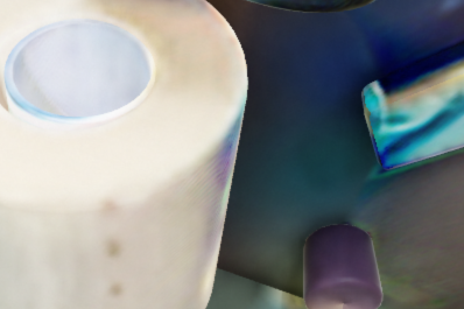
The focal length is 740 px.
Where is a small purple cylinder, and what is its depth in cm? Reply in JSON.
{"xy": [336, 248], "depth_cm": 19.1}
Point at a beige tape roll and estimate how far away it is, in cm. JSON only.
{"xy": [75, 227], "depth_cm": 11.3}
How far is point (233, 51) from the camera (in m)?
0.125
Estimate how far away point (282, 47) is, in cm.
15.4
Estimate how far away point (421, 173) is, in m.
0.180
